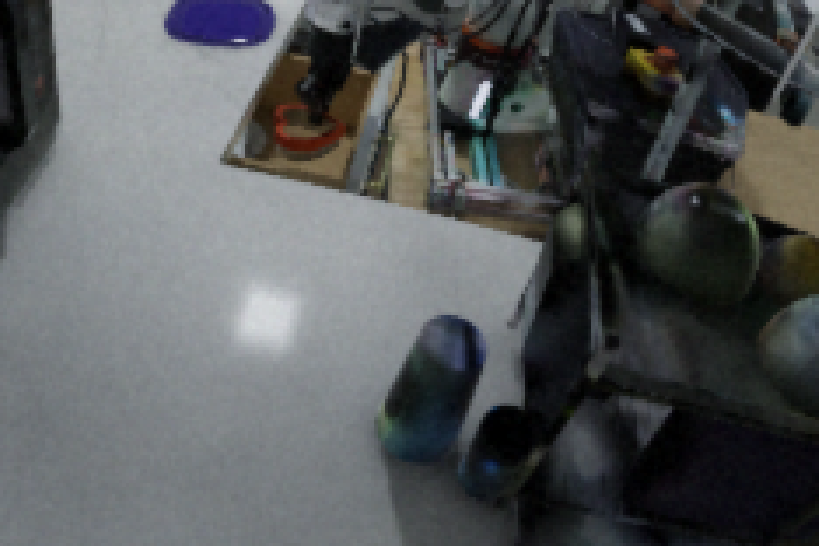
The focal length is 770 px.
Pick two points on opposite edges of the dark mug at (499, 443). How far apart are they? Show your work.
Real size ≈ 9.2 cm
Endpoints: (467, 492), (522, 409)
Size in the image = √((522 - 467)² + (492 - 409)²) = 100 px
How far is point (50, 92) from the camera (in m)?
0.830
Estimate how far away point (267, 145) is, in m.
1.274
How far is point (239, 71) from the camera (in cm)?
105.6
